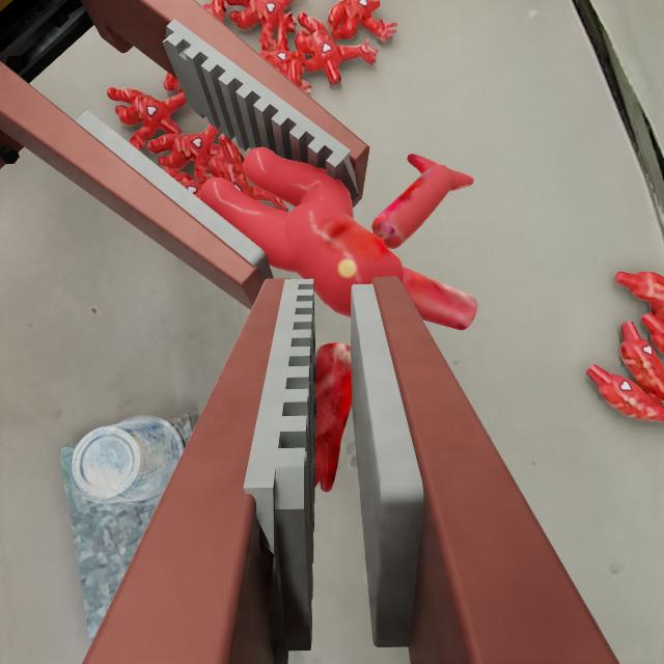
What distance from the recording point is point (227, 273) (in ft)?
0.255

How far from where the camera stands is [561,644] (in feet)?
0.079

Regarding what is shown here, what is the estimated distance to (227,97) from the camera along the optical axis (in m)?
0.088

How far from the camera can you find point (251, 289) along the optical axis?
0.083 meters

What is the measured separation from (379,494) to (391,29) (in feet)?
1.022

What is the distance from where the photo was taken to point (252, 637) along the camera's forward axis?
3.1 cm

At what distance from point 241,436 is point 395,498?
0.50 inches

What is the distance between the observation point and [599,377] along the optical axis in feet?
0.771

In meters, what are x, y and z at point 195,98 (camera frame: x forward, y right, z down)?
(0.099, -0.027, -0.047)

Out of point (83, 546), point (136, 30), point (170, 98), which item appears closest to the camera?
point (136, 30)

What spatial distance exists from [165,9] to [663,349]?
253mm

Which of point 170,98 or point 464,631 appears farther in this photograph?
point 170,98

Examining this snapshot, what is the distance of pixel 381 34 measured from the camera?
285mm

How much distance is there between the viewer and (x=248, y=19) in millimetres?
284

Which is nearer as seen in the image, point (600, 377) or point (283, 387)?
point (283, 387)

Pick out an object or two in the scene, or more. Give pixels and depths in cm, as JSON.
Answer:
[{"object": "clear cup", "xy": [98, 474], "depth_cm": 18.6}]

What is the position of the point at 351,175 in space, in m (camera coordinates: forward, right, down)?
(0.085, 0.003, -0.027)
